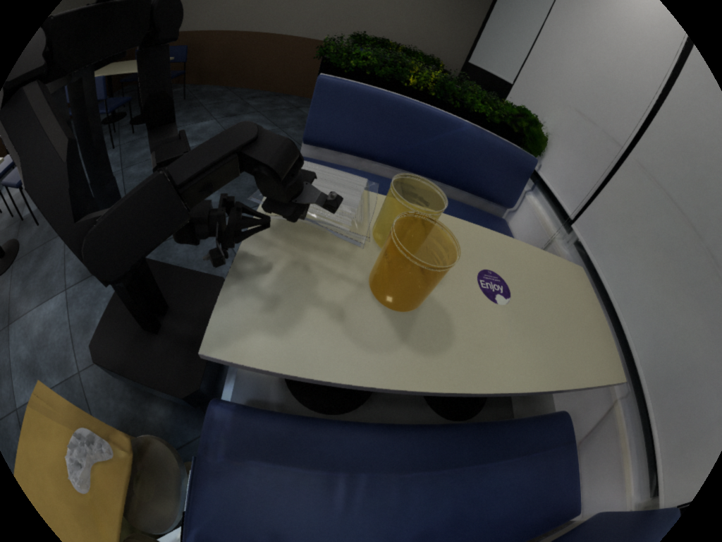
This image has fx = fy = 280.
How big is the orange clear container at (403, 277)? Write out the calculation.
Real size ≈ 21.2 cm
Edges: (376, 298), (441, 222)
Size in the image = √((441 − 376)² + (298 − 222)²) = 100 px
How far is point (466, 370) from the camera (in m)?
0.55
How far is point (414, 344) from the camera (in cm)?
55.4
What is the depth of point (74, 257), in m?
1.17
